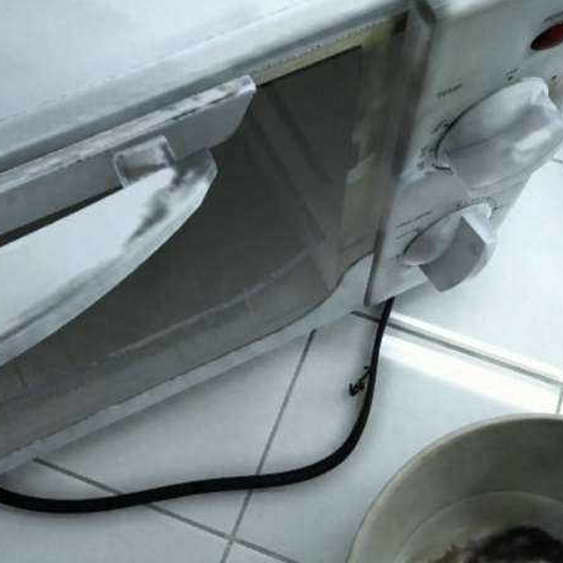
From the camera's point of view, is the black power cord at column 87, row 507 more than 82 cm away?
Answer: No.
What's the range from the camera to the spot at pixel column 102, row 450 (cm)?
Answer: Approximately 35.7 cm.
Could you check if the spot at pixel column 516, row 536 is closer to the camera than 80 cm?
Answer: Yes.
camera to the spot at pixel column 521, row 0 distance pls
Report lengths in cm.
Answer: Approximately 20.5 cm.
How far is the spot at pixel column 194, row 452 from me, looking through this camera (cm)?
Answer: Approximately 35.7 cm.
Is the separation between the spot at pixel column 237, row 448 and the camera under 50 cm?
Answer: Yes.
